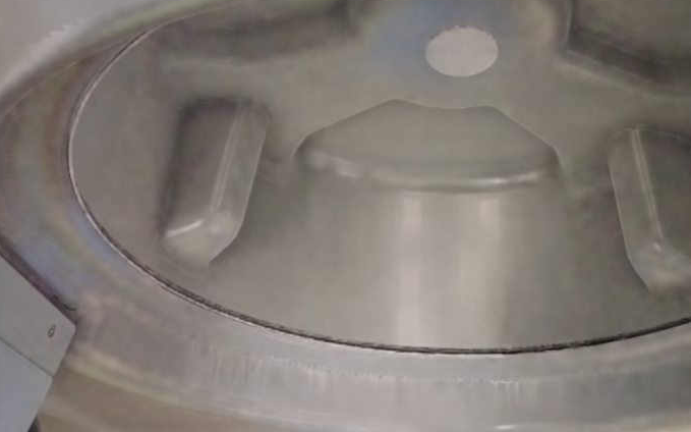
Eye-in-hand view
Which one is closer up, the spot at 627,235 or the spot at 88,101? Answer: spot at 88,101
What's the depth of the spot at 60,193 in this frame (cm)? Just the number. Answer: 20.8
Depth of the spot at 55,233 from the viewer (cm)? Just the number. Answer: 22.6
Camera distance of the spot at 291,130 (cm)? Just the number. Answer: 30.8
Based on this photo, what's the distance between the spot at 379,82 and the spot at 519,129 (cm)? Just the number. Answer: 8.1
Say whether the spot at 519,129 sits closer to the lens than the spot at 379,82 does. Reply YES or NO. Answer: NO
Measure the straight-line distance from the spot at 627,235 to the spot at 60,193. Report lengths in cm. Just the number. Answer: 20.4
